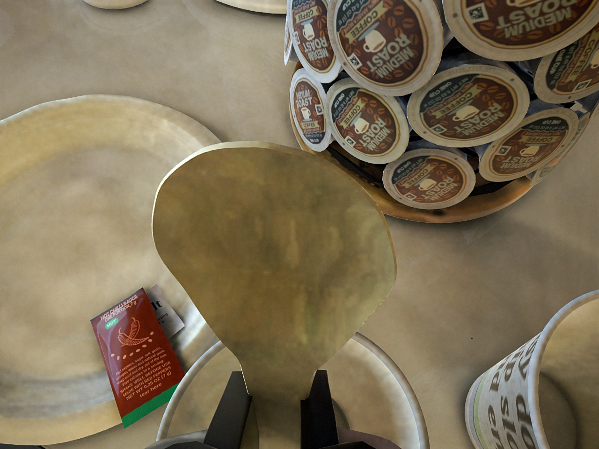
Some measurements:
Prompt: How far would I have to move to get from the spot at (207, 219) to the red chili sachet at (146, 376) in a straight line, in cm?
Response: 20.0 centimetres

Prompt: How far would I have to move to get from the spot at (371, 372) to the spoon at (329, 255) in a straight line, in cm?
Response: 11.6 centimetres

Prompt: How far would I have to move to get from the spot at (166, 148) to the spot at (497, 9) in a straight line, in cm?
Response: 23.4 centimetres

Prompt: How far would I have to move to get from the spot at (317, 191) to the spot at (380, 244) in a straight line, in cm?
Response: 1.1 centimetres

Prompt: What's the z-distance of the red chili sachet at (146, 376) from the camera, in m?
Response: 0.238 metres

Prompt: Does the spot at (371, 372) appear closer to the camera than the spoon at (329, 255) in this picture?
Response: no

